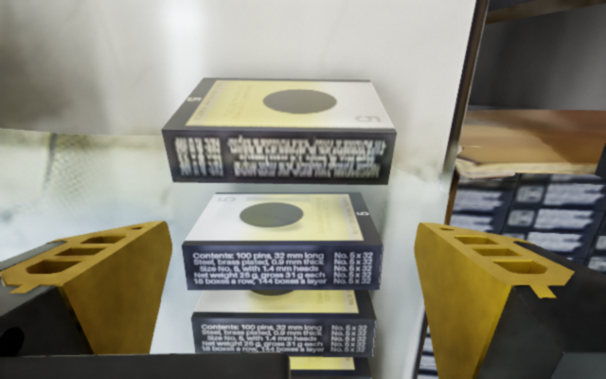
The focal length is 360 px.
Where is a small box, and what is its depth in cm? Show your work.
Pixel: (235, 120)
Edges: (161, 129), (396, 132)
Size in the image = √((396 − 161)² + (132 − 129)²) = 235 px
True size ≈ 6.6 cm
Depth = focal length × true size ÷ size in the image = 360 × 6.6 ÷ 235 = 10.1 cm
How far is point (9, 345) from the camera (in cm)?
6.7
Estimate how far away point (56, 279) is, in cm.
7.8
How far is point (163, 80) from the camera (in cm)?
14.7
